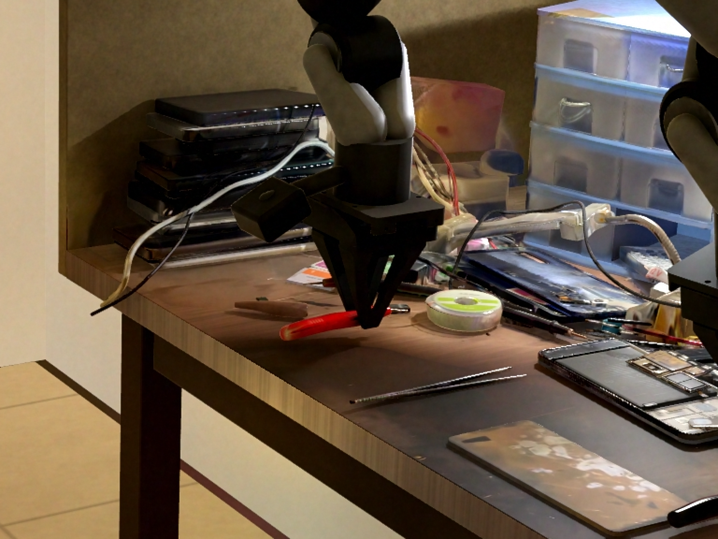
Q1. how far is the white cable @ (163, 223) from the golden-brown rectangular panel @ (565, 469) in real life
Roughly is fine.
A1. 0.5 m.

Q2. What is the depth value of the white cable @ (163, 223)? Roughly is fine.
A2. 1.6 m.

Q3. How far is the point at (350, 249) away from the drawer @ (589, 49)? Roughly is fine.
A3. 0.3 m.

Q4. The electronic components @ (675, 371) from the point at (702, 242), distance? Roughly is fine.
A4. 0.4 m.

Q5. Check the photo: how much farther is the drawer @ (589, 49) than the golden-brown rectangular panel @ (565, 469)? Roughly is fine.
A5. 0.4 m.

